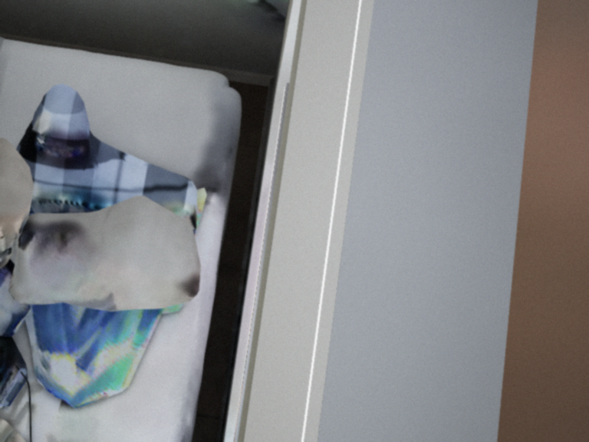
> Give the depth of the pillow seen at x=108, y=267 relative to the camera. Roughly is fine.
4.3 m
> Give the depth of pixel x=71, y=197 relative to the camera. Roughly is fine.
4.5 m
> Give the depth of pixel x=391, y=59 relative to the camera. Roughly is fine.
3.3 m
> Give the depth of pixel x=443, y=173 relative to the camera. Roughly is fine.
3.2 m
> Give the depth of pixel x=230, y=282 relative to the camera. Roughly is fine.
5.3 m
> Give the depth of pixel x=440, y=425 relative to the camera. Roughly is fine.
3.0 m
